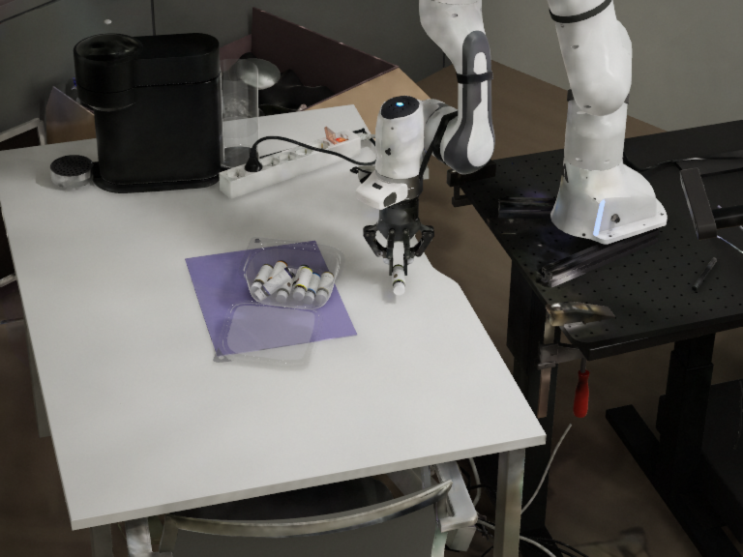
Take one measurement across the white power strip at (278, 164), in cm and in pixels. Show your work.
True size ≈ 5.9 cm
Endpoints: (275, 153), (284, 180)
Apparent size = √((284 − 275)² + (180 − 153)²) = 28 px
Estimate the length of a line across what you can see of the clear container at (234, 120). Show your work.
True size ≈ 8.1 cm
Endpoints: (218, 120), (258, 120)
Apparent size = 258 − 218 = 40 px
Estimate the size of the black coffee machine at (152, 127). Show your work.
True size ≈ 32.1 cm
Endpoints: (145, 35), (157, 191)
Apparent size = √((157 − 145)² + (191 − 35)²) = 156 px
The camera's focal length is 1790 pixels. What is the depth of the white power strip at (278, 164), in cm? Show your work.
Depth = focal length × true size ÷ apparent size = 1790 × 5.9 ÷ 28 = 377.2 cm
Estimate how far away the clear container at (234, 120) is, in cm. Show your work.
Depth = focal length × true size ÷ apparent size = 1790 × 8.1 ÷ 40 = 362.5 cm
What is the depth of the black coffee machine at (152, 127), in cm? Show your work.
Depth = focal length × true size ÷ apparent size = 1790 × 32.1 ÷ 156 = 368.3 cm
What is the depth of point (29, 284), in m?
3.390
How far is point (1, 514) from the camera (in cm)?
395.9
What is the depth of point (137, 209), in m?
3.617
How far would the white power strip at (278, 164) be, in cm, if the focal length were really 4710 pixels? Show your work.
Depth = focal length × true size ÷ apparent size = 4710 × 5.9 ÷ 28 = 992.5 cm
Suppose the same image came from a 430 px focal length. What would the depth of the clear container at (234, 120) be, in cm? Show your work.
Depth = focal length × true size ÷ apparent size = 430 × 8.1 ÷ 40 = 87.1 cm
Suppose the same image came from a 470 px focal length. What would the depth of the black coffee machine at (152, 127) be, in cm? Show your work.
Depth = focal length × true size ÷ apparent size = 470 × 32.1 ÷ 156 = 96.7 cm
